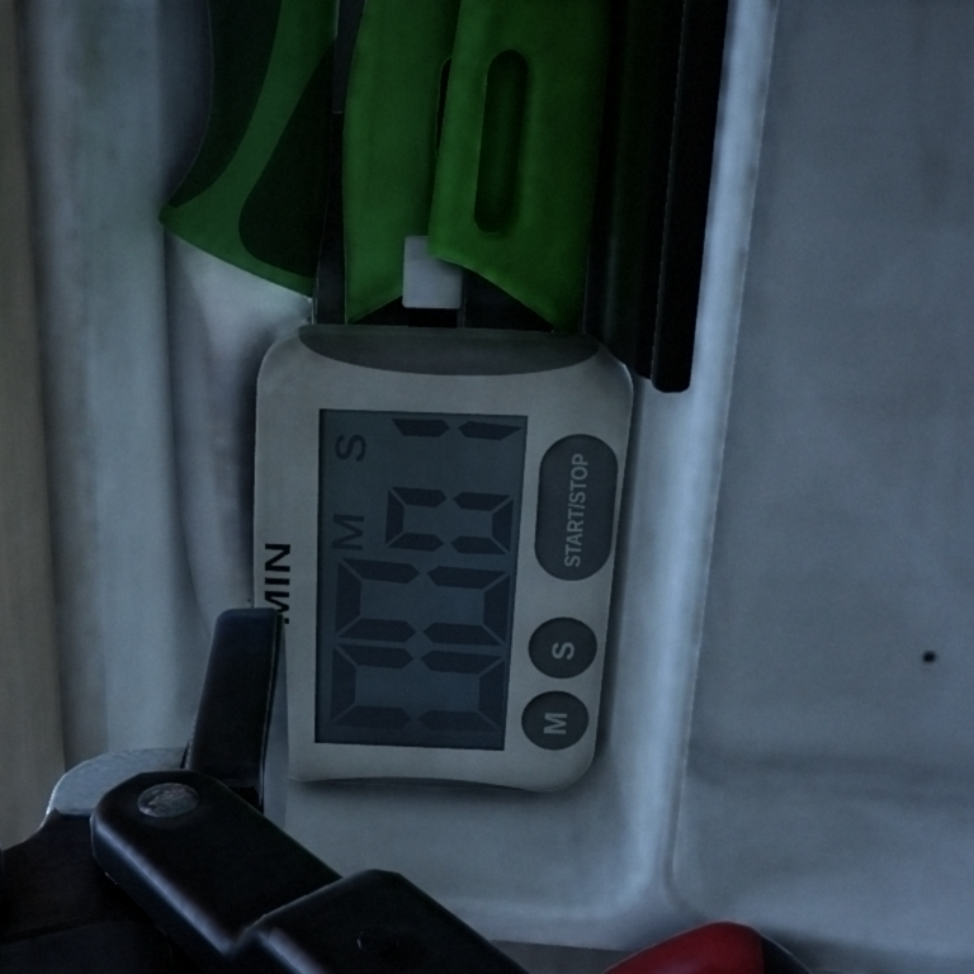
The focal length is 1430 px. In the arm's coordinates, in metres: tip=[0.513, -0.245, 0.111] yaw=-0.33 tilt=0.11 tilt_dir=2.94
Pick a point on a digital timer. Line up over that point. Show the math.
Digital timer: at (506, 511)
Where the gripper would land: (595, 458)
Offset right in the picture: about -0.014 m
Offset up in the picture: about -0.010 m
Picture right, in the arm's axes = (cos(yaw), sin(yaw)) = (cos(-0.33), sin(-0.33)) = (0.946, -0.324)
Picture up, in the arm's axes = (-sin(yaw), cos(yaw)) = (0.324, 0.946)
Move = offset right * picture right + offset up * picture up = -0.014 * (0.946, -0.324) + (-0.010) * (0.324, 0.946) = (-0.016, -0.005) m
Goal = tip + move = (0.513, -0.245) + (-0.016, -0.005) = (0.497, -0.250) m
Length of the move = sqrt((-0.016)^2 + (-0.005)^2) = 0.017 m
Lined up to begin with (within 0.02 m)? 0.017 < 0.02, so yes
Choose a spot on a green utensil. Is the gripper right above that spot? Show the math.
Green utensil: at (485, 202)
Where the gripper would land: (595, 458)
Offset right in the picture: about -0.019 m
Offset up in the picture: about 0.040 m
Picture right, in the arm's axes = (cos(yaw), sin(yaw)) = (cos(-0.33), sin(-0.33)) = (0.946, -0.324)
Picture up, in the arm's axes = (-sin(yaw), cos(yaw)) = (0.324, 0.946)
Move = offset right * picture right + offset up * picture up = -0.019 * (0.946, -0.324) + 0.040 * (0.324, 0.946) = (-0.005, 0.044) m
Goal = tip + move = (0.513, -0.245) + (-0.005, 0.044) = (0.508, -0.201) m
Length of the move = sqrt((-0.005)^2 + 0.044^2) = 0.044 m
Lined up (within 0.02 m)? 0.044 >= 0.02, so no
